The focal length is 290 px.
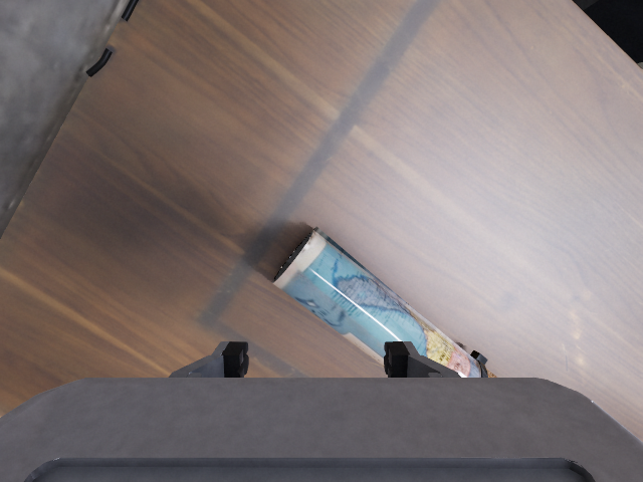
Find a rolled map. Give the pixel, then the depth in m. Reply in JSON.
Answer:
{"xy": [313, 286], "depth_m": 0.263}

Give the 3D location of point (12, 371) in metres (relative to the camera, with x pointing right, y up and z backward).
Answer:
(-0.355, -0.150, -0.336)

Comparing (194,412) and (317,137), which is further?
(317,137)

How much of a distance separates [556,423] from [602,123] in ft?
1.15

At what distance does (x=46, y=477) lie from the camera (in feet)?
0.25

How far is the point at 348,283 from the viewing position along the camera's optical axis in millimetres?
269

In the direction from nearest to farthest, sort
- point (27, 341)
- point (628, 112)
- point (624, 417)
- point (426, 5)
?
point (426, 5)
point (628, 112)
point (27, 341)
point (624, 417)

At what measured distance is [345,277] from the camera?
0.885 ft

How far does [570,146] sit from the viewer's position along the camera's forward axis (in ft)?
1.00

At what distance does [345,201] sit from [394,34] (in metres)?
0.17

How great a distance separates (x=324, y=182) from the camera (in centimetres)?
30.6

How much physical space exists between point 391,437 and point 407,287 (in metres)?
0.26

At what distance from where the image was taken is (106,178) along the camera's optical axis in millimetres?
300

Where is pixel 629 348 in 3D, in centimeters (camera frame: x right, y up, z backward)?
(37.1, -13.0, -35.2)

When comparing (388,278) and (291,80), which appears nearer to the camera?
(291,80)

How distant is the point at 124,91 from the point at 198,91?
72mm

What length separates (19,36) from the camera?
0.742 feet

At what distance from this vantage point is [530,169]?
309 millimetres
